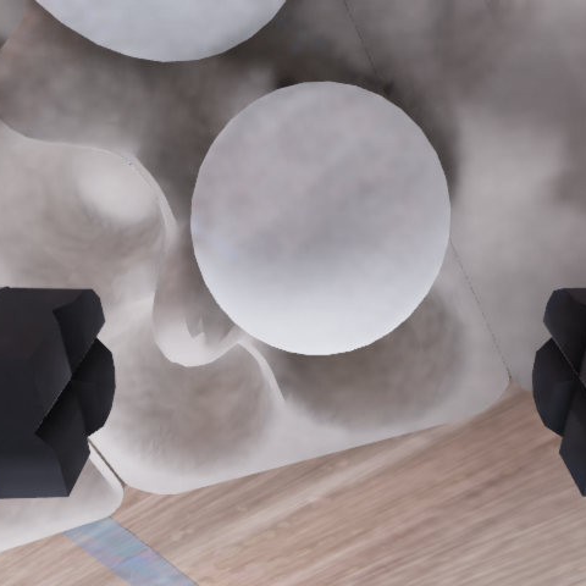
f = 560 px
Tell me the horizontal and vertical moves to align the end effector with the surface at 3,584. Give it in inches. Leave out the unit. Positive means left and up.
5.1, -6.9

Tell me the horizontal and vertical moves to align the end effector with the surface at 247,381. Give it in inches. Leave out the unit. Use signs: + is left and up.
0.8, -2.2

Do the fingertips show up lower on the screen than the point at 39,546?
no

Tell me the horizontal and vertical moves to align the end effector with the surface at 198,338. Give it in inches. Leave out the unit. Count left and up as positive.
0.9, -0.6

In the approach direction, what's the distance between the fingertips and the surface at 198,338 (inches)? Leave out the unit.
0.9

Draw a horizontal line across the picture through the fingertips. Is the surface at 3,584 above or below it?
below

